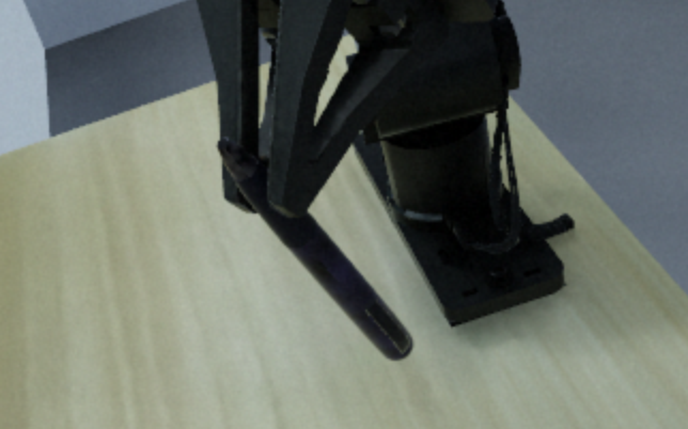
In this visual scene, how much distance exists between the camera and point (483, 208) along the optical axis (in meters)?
0.605

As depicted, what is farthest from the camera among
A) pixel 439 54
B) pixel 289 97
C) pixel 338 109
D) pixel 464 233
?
pixel 464 233

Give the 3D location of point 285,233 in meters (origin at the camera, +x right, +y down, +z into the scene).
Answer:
(-0.017, 0.006, 0.290)

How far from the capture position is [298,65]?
0.267 meters

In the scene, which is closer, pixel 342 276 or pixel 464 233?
pixel 342 276

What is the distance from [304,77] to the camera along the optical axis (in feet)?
0.874

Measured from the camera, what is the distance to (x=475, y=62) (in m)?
0.525

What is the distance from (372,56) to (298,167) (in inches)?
1.96

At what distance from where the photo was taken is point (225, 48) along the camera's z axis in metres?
0.277

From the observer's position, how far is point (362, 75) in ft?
0.983

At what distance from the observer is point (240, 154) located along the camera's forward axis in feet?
0.871

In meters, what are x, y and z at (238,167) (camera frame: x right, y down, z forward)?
(-0.028, -0.013, 0.267)

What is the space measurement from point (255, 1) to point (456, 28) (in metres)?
0.260

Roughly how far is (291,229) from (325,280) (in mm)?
30

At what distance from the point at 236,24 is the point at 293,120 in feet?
0.106

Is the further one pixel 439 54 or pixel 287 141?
pixel 439 54

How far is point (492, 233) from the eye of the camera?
1.956ft
